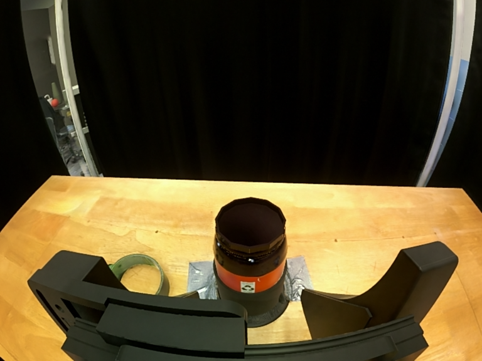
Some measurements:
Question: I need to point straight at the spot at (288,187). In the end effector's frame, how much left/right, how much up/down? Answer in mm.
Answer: Right 84 mm, down 37 mm.

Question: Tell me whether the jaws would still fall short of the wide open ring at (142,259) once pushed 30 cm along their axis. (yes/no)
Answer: No.

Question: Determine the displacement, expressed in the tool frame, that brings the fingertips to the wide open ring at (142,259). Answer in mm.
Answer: Left 148 mm, down 74 mm, forward 116 mm.

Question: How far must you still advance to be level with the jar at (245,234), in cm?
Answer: About 4.5 cm.

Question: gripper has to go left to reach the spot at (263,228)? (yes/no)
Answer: No.

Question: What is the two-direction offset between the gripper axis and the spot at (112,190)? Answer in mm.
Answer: Left 299 mm, down 47 mm.

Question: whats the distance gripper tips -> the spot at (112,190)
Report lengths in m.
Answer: About 0.424 m.

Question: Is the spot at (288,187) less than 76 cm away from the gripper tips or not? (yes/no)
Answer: Yes.

